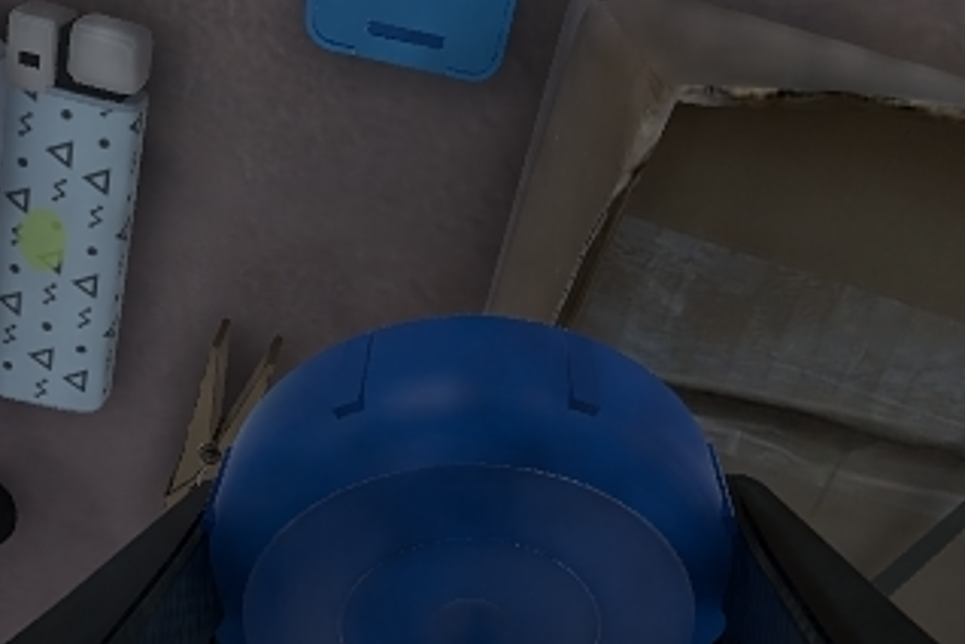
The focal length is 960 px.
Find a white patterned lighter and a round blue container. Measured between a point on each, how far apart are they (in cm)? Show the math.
White patterned lighter: at (77, 156), depth ≈ 17.6 cm
Round blue container: at (508, 514), depth ≈ 7.9 cm
Offset across the image ≈ 8.8 cm
Depth offset = 17.6 − 7.9 = 9.7 cm
Distance = √(offset across the image² + depth offset²) = √(8.8² + 9.7²) = 13.1 cm
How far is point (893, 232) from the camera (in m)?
0.197
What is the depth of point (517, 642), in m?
0.087
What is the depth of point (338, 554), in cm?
8.1
